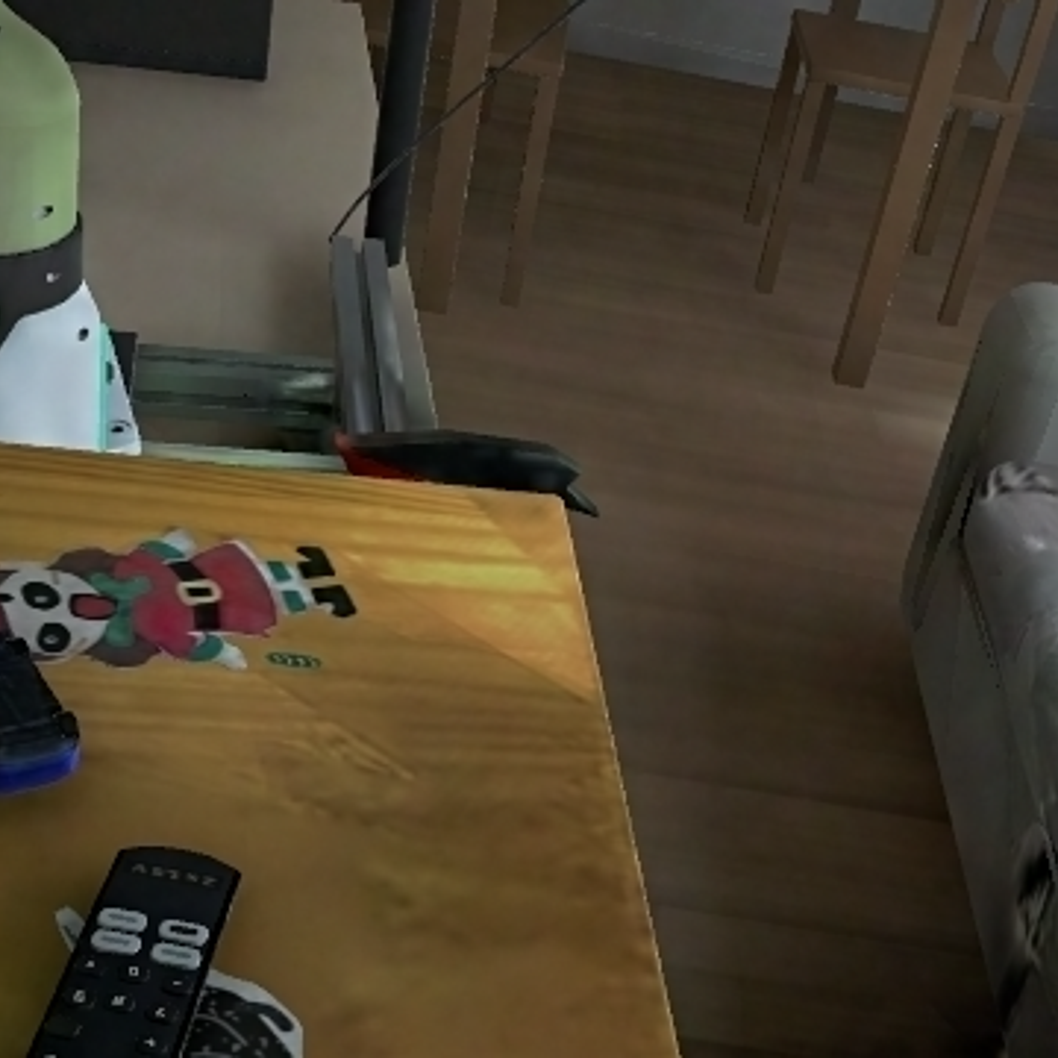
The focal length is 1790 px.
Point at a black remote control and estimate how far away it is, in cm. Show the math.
Position in the image: (133, 991)
Endpoints: (76, 941), (205, 986)
Size in the image = √((205 − 76)² + (986 − 941)²) = 137 px
Real size ≈ 3.7 cm
Depth = focal length × real size / size in the image = 1790 × 3.7 / 137 = 48.3 cm
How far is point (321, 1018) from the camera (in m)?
0.488
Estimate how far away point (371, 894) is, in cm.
53.2
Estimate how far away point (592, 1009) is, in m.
0.508
